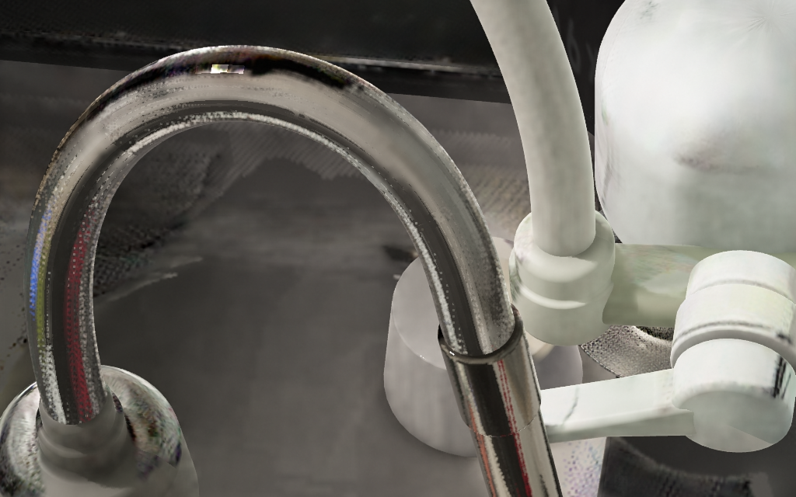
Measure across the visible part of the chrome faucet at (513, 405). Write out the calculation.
Real size ≈ 1.8 cm
Opposite edges: (462, 418), (541, 398)
Apparent size = √((541 − 462)² + (418 − 398)²) = 81 px
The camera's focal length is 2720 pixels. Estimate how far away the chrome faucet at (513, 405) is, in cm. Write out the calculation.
Distance from the camera = focal length × real size ÷ apparent size = 2720 × 1.8 ÷ 81 = 60.4 cm
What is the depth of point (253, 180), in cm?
114.6
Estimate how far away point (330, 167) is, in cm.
113.1
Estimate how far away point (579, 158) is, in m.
0.781
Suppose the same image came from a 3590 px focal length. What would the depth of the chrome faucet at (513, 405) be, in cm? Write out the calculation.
Distance from the camera = focal length × real size ÷ apparent size = 3590 × 1.8 ÷ 81 = 79.8 cm
